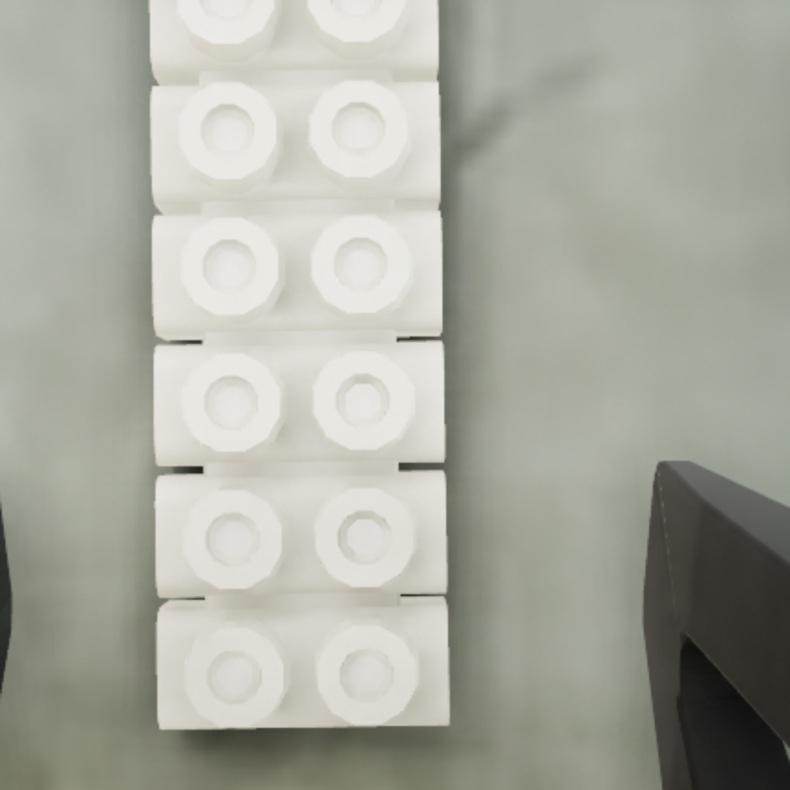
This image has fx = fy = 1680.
pixel [492, 125] left or right of hand = right
the white plastic connector strip at [308, 249] above/below tool axis (wrist cam) (cm) = 1.5 up
the white plastic connector strip at [308, 249] horizontal offset from tool tip (cm) = 0.2 left
fingertip-to-pixel [306, 266] displacement (cm) = 0.2 left / 1.3 up / 1.9 forward
